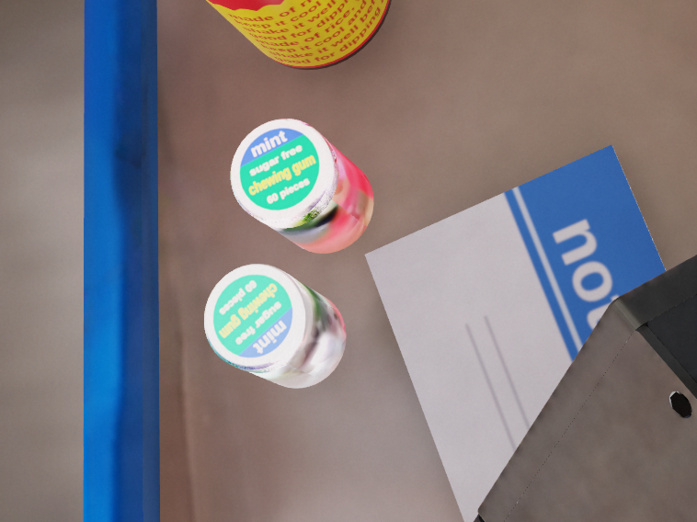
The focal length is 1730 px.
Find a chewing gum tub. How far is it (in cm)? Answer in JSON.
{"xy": [302, 191], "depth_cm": 82.1}
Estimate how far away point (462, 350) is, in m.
0.854
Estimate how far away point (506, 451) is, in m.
0.837
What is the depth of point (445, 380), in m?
0.855
